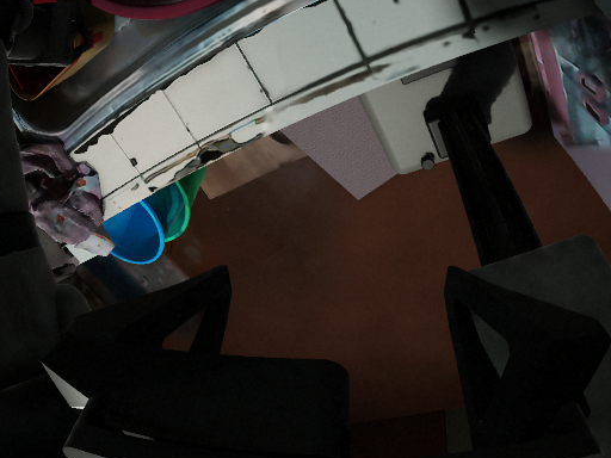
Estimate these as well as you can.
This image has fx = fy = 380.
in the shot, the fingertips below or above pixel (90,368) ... Above.
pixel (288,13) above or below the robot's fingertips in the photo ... Above.
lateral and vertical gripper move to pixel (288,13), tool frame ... Left by 5 centimeters / up by 12 centimeters.
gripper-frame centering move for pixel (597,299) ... Right by 23 centimeters / down by 10 centimeters.
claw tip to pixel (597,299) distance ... 27 centimeters.
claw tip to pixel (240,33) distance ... 30 centimeters.
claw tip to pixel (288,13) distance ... 29 centimeters.
